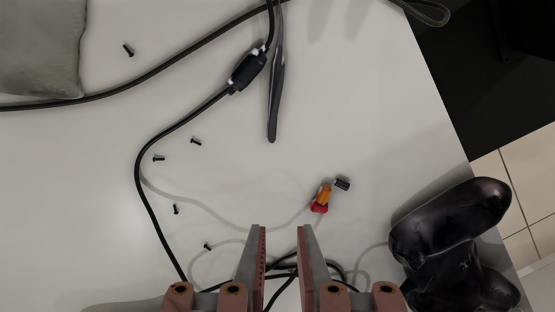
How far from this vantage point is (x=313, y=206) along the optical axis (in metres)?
0.33

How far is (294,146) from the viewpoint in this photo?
30.8 centimetres

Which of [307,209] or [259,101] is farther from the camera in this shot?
[307,209]

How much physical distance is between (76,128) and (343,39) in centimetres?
20.9

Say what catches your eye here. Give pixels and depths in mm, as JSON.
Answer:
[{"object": "small orange cylinder", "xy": [321, 196], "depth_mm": 320}, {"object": "black tweezers", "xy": [277, 71], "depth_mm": 271}, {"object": "long black cord", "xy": [230, 26], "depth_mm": 256}, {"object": "black cable", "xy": [256, 55], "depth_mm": 262}, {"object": "black game controller", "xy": [445, 247], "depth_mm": 311}]

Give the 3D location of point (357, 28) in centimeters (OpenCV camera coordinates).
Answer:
(5.8, -9.2, 27.1)

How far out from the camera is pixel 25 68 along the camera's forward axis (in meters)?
0.26

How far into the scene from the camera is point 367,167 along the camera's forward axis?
324mm

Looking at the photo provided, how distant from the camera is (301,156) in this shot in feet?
1.02

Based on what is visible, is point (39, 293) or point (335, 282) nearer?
point (335, 282)

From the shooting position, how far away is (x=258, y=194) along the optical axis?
0.33 metres

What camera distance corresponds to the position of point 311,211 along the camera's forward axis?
32.6cm

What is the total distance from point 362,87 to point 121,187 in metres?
0.21

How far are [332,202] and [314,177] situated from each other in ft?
0.10

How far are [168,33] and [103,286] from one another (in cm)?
24.4

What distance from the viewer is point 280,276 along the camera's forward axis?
1.159ft

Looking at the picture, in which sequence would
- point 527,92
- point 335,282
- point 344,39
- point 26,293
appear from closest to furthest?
point 335,282 → point 344,39 → point 26,293 → point 527,92

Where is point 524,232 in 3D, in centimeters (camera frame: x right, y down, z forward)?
(93.8, 29.1, 142.5)
